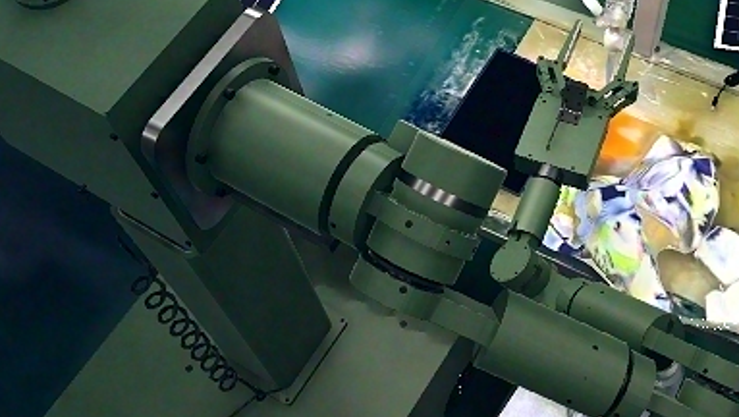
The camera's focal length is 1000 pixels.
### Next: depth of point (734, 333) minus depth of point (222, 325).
About -0.9 feet

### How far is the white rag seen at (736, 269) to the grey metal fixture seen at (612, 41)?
About 1.1 feet

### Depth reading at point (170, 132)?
About 2.9 feet

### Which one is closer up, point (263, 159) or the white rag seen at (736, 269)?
Point (263, 159)

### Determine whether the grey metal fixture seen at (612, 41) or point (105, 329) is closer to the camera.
The grey metal fixture seen at (612, 41)

